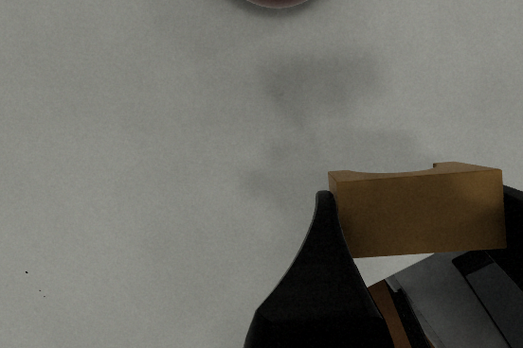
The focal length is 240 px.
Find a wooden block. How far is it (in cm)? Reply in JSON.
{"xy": [473, 194], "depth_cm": 8.7}
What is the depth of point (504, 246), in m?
0.09
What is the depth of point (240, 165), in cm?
19.9
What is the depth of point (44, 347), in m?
0.26
